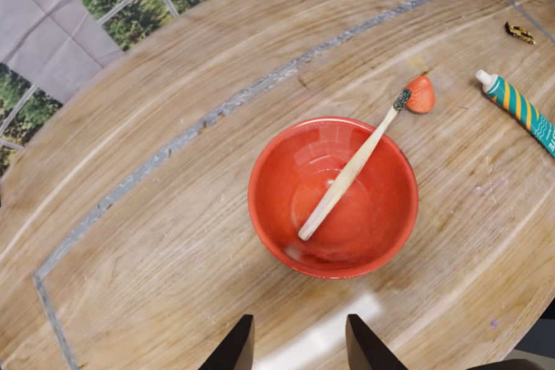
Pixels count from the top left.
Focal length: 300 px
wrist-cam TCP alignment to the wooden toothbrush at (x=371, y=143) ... 7.5 cm to the right / 4.4 cm up
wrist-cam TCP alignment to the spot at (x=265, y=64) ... 4.2 cm to the left / 13.2 cm up
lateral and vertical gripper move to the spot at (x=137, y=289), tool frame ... 19.3 cm to the left / 12.0 cm down
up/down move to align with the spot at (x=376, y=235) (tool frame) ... 4.7 cm down
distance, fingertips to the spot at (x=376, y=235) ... 19.5 cm
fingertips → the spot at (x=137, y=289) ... 28.1 cm
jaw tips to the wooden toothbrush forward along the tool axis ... 19.5 cm
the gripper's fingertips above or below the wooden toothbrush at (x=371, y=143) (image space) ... below
